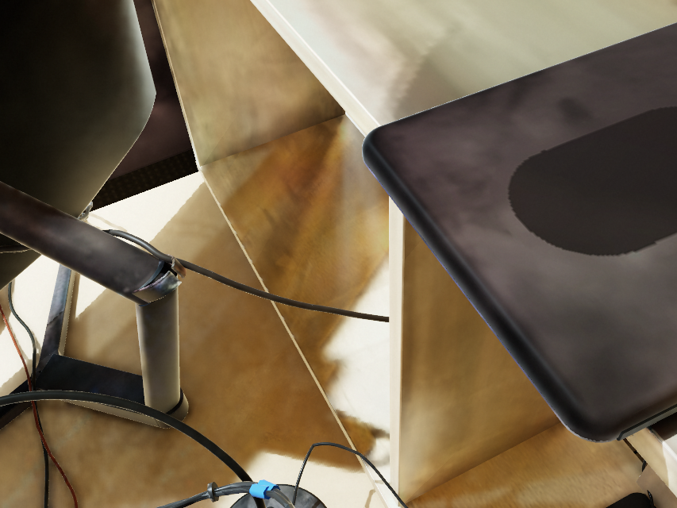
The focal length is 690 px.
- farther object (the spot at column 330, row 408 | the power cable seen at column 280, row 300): The spot at column 330, row 408.
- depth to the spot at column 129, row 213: 103 cm.
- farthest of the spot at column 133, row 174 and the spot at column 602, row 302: The spot at column 133, row 174.
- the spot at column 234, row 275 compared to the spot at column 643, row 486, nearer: The spot at column 643, row 486.
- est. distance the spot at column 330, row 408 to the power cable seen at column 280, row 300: 22 cm.
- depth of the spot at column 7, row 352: 87 cm.
